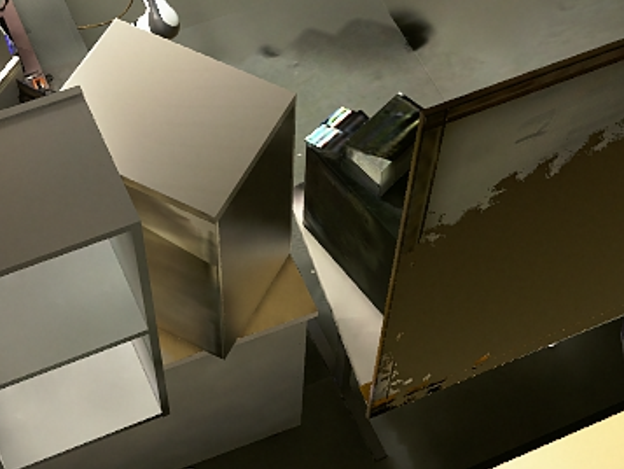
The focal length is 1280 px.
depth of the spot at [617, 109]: 2.50 meters
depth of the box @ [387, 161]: 3.18 meters
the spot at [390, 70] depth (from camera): 4.95 meters
